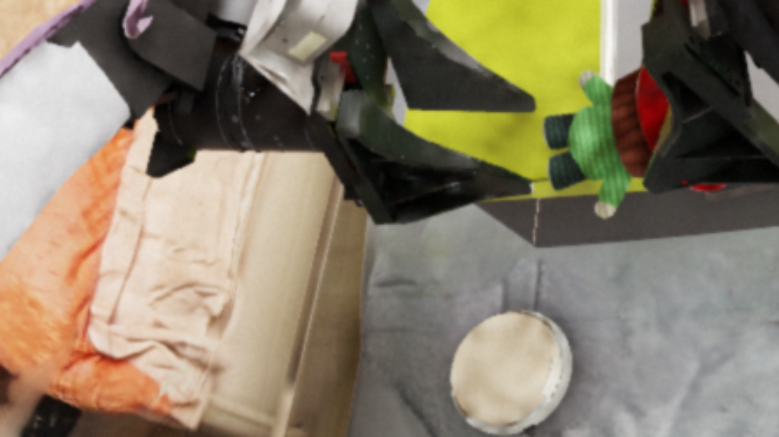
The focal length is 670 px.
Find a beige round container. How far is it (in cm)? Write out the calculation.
Position in the image: (514, 372)
Endpoints: (468, 421), (554, 322)
Apparent span = √((554 - 468)² + (421 - 322)²) = 131 px
Physical span ≈ 10.2 cm
Depth = focal length · physical span / apparent span = 670 · 10.2 / 131 = 52.2 cm
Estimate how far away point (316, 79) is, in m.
0.307
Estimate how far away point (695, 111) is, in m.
0.232
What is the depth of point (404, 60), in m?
0.370
